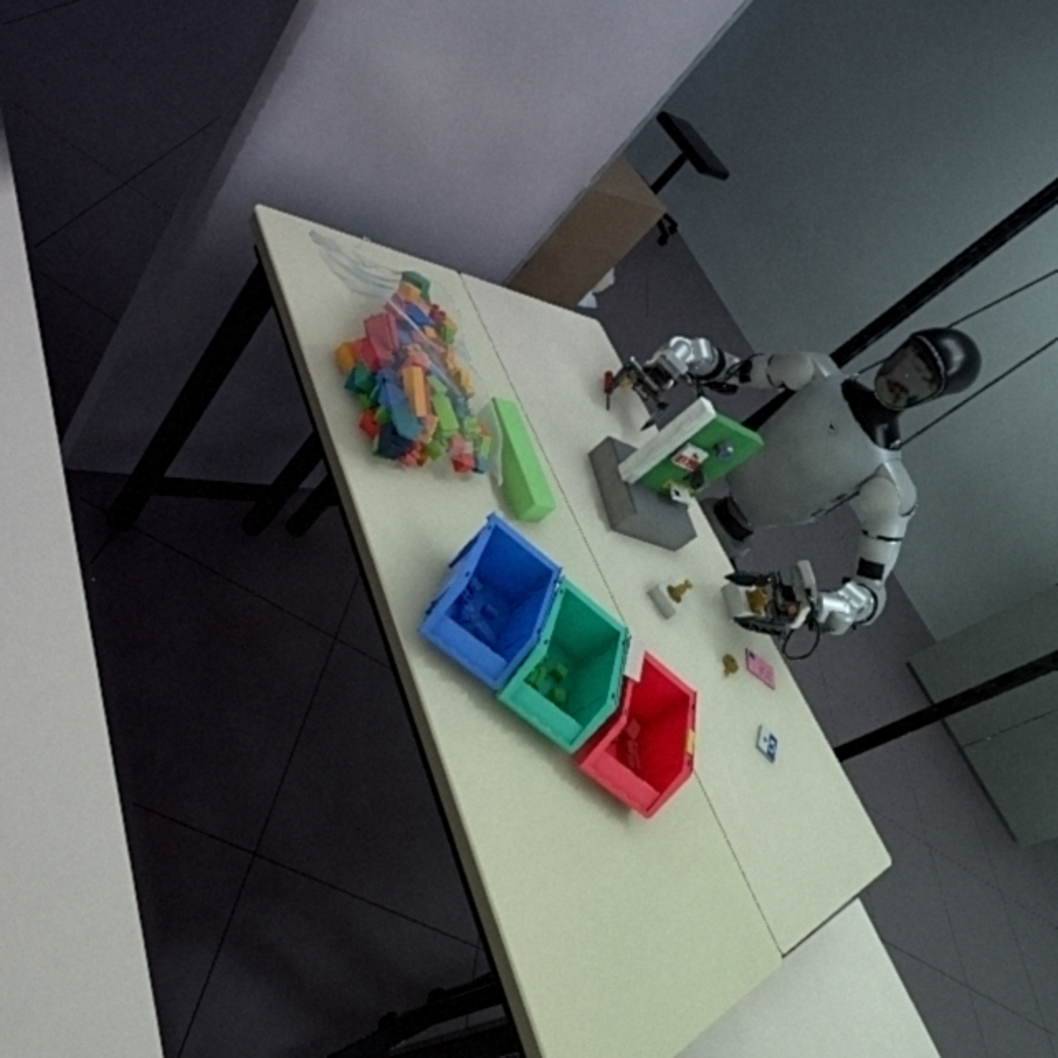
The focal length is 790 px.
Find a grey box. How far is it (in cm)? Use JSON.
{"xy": [645, 485], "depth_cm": 125.5}
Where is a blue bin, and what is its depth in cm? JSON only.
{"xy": [511, 574], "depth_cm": 93.5}
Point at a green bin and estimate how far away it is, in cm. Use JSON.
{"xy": [592, 693], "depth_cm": 89.4}
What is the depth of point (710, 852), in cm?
95.0
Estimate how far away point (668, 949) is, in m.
0.824
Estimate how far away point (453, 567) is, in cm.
91.1
